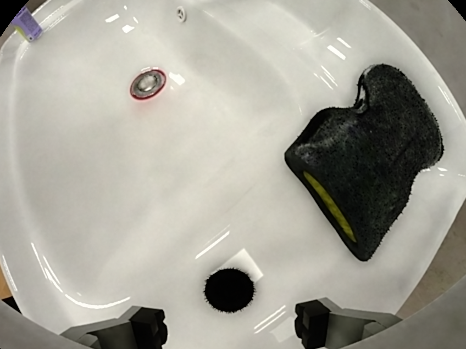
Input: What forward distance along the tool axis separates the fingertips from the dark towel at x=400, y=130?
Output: 14 mm forward.
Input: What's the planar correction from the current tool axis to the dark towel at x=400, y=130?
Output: 128 mm to the right and 109 mm up in the tool frame.
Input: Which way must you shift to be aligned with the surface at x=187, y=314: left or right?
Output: Left.
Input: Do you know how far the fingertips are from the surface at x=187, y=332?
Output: About 75 mm from the surface at x=187, y=332.
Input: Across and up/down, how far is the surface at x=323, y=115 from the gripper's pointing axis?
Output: The sideways and vertical offset from the gripper's axis to the surface at x=323, y=115 is 67 mm to the right and 120 mm up.
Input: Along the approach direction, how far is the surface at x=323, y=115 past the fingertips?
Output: Close to 33 mm.
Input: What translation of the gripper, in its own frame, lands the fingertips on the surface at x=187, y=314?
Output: In the end effector's own frame, reaching the surface at x=187, y=314 takes a move of 31 mm to the left, 25 mm down and 52 mm forward.
